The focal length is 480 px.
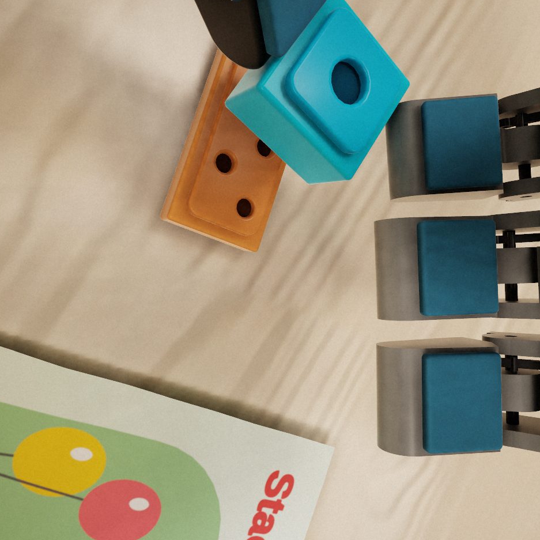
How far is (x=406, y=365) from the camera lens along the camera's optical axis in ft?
0.361

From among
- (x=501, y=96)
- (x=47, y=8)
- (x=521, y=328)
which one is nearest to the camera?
(x=47, y=8)

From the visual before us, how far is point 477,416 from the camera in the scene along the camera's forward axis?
10.9 centimetres

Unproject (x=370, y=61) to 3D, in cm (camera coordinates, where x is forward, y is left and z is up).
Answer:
(11.2, -2.3, 4.8)

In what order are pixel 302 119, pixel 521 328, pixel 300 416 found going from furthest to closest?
1. pixel 521 328
2. pixel 300 416
3. pixel 302 119

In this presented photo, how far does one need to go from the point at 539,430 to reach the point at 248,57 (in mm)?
112

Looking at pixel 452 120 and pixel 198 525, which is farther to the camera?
pixel 198 525

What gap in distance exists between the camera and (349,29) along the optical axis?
0.355ft

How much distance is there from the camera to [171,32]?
5.79 inches

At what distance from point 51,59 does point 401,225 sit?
10.4 cm

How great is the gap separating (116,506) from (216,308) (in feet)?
0.218

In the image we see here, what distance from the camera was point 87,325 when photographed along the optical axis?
143 millimetres

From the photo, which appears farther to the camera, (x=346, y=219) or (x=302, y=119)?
(x=346, y=219)

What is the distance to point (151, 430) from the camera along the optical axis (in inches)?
5.84

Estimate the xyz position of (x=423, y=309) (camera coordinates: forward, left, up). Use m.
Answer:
(0.111, -0.035, -0.009)

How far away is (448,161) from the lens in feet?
0.391

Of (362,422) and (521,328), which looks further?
(521,328)

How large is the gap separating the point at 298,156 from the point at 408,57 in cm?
10.4

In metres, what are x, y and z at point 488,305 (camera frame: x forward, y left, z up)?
(0.112, -0.051, -0.008)

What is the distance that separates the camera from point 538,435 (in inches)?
4.53

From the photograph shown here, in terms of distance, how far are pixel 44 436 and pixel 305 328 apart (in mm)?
92

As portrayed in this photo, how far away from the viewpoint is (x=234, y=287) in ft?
0.542

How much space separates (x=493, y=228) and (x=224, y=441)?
106 mm
